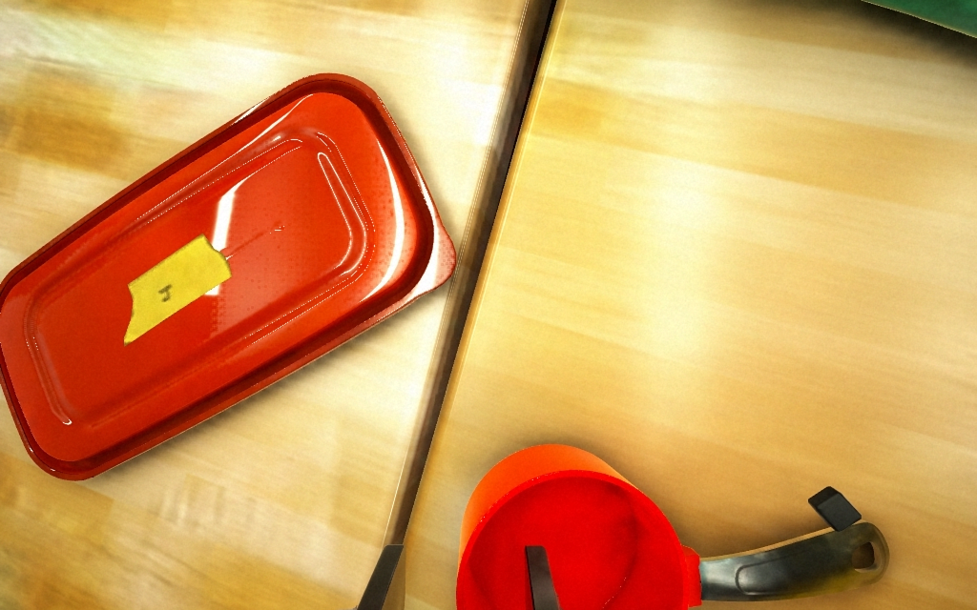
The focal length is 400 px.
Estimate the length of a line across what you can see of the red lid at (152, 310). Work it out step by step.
Actual span: about 23.6 cm
Endpoints: (5, 397), (414, 157)
Span in the image = sqrt((414 - 5)^2 + (397 - 157)^2) = 474 px
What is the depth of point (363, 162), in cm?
17.3
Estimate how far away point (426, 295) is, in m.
0.18
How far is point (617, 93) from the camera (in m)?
0.17
